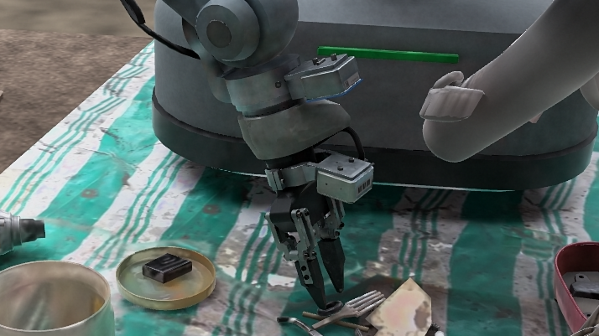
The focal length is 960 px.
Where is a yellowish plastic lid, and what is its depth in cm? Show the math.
Position in the image: (131, 271)
Endpoints: (115, 278), (215, 278)
Apparent size = 215 − 115 = 100 px
True size ≈ 11.1 cm
Distance = focal length × true size ÷ apparent size = 960 × 11.1 ÷ 100 = 106.6 cm
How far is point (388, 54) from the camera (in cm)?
108.9
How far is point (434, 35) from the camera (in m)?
1.08
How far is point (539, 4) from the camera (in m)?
1.11
